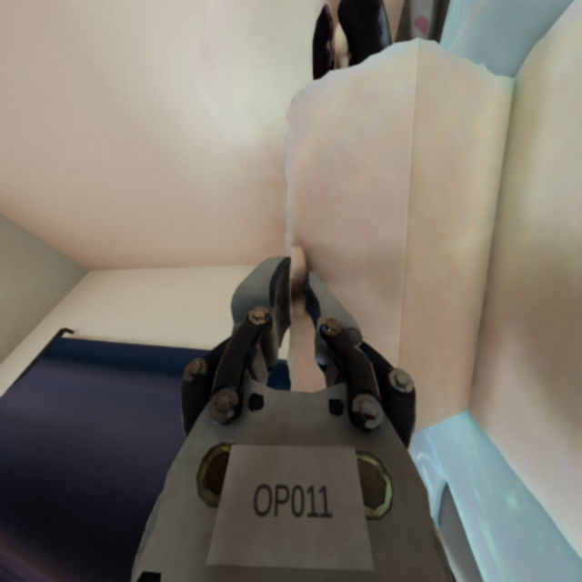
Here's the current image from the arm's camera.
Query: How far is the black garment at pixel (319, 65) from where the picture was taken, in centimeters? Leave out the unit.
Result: 35
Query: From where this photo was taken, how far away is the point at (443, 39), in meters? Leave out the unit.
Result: 0.20
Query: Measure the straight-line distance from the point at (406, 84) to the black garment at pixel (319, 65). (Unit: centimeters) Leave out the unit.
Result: 40
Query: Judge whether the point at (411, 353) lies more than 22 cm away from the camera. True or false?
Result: False
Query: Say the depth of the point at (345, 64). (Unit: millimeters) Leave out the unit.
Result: 302
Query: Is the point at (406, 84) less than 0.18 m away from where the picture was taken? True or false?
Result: True
